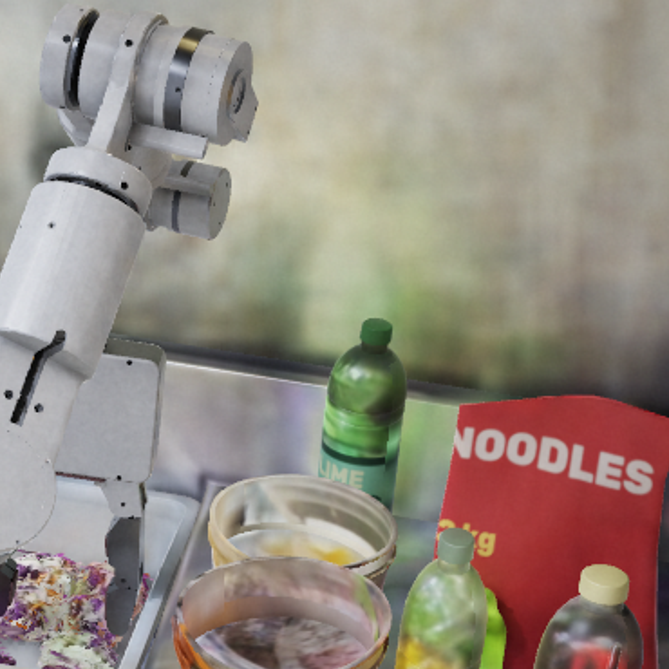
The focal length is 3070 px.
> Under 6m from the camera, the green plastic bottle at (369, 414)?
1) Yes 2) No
1
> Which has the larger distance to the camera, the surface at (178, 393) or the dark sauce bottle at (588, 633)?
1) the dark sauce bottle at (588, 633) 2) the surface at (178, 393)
2
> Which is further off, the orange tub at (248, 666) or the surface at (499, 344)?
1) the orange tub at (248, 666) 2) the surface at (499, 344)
2
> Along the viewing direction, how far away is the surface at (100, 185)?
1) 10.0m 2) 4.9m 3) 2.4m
3
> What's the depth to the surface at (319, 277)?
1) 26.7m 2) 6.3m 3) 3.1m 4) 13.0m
3
